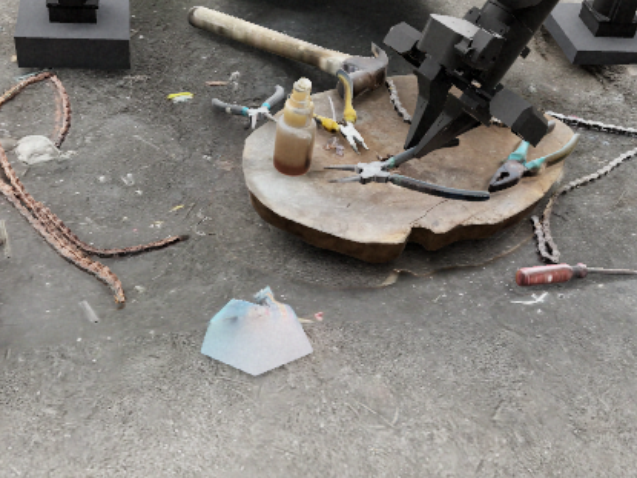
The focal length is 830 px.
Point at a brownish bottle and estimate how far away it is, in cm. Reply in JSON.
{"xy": [301, 134], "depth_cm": 82.5}
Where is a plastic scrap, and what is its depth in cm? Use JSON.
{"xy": [240, 326], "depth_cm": 77.8}
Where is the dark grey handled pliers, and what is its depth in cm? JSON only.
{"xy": [364, 175], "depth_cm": 80.9}
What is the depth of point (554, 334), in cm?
81.2
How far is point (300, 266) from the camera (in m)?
0.854
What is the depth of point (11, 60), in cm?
105.8
